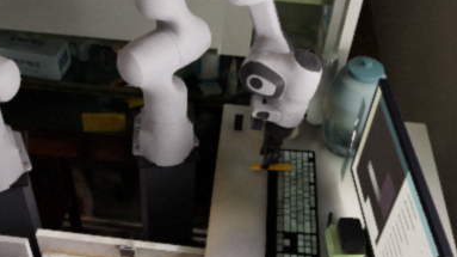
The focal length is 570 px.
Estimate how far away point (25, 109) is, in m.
2.131
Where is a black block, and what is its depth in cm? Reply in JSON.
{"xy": [347, 248], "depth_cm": 131.5}
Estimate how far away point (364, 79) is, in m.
1.410
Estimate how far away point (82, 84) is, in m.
1.897
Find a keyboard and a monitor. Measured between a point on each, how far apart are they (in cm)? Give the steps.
Keyboard: at (297, 249), depth: about 135.6 cm
Monitor: at (426, 256), depth: about 100.7 cm
Offset in the image plane: about 17.2 cm
Depth offset = 135.6 - 100.7 = 34.9 cm
Straight-line distance = sqrt(offset in the image plane^2 + depth offset^2) = sqrt(17.2^2 + 34.9^2) = 38.9 cm
